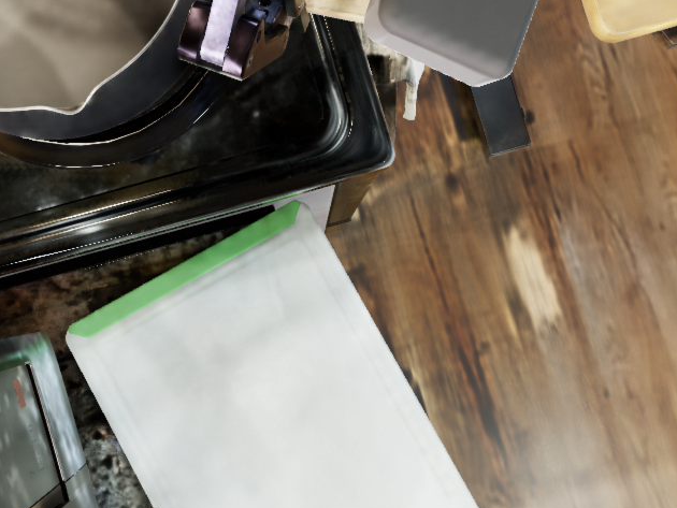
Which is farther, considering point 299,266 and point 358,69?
point 299,266

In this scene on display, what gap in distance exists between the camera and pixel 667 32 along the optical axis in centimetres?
72.3

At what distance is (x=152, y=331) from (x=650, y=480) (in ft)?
3.79

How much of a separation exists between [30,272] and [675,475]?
4.077 feet

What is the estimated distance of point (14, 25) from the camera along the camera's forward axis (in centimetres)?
52.3

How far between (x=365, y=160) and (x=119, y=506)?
0.30 metres

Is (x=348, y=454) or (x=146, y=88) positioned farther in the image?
(x=348, y=454)

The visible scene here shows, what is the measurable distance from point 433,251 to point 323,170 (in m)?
0.94

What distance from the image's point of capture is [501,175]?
146.6 centimetres

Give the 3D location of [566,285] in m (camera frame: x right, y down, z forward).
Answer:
(0.404, 0.054, 1.464)

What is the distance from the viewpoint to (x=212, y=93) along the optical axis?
541 millimetres

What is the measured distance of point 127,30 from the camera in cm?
52.5

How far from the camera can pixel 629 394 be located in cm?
146.2

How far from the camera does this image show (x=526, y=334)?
145.9cm

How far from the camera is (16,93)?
521 millimetres

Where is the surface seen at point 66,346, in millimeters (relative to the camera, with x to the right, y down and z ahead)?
(-199, 67, 589)
